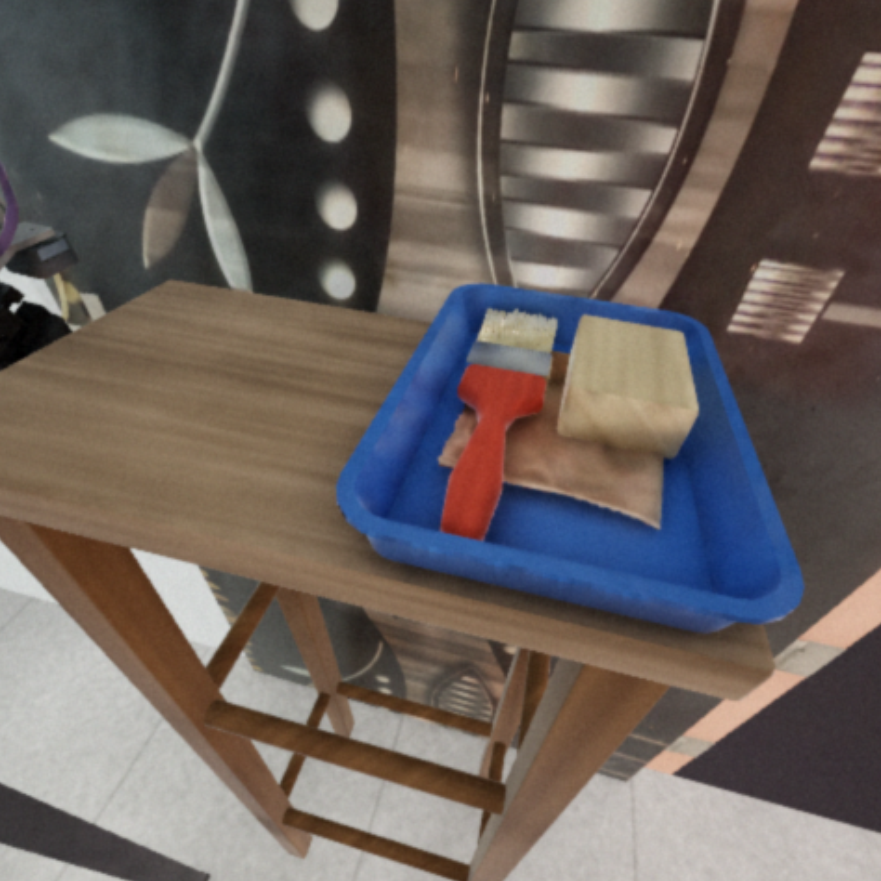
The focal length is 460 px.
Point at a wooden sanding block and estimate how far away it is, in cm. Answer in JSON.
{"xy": [645, 370], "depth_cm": 24.0}
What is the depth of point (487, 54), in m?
0.321
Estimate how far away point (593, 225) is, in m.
0.373
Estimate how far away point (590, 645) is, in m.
0.183
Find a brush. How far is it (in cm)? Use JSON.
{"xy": [473, 495], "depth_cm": 19.2}
